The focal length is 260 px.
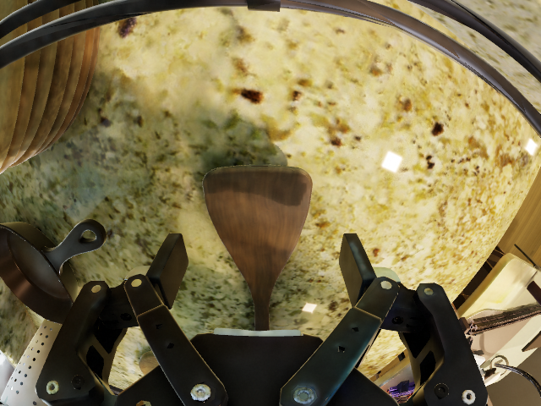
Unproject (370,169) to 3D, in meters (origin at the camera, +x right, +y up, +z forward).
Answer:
(0.076, 0.025, 0.186)

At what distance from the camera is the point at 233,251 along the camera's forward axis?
0.686ft

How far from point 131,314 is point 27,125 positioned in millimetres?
132

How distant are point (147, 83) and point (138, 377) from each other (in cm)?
48.9

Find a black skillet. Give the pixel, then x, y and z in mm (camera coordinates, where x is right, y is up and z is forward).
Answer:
(36, 273), at (-312, -94, 237)

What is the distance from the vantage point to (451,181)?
19.1 centimetres

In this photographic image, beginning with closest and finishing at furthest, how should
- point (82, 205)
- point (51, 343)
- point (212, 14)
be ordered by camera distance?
1. point (212, 14)
2. point (82, 205)
3. point (51, 343)

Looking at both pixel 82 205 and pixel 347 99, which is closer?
pixel 347 99

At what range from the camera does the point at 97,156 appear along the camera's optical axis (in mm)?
177

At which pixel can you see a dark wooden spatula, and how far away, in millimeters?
[265, 195], 170 millimeters

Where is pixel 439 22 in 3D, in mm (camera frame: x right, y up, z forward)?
(123, 131, 127)

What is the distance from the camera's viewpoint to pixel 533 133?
6.47 inches

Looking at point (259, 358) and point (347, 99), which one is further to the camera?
point (347, 99)

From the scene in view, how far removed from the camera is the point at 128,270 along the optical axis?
0.23m

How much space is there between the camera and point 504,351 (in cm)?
54.6

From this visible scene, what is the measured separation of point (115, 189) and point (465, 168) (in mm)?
305

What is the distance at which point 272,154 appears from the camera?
0.593 feet

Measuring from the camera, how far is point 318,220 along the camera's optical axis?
0.21m

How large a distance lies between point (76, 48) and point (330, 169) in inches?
7.73
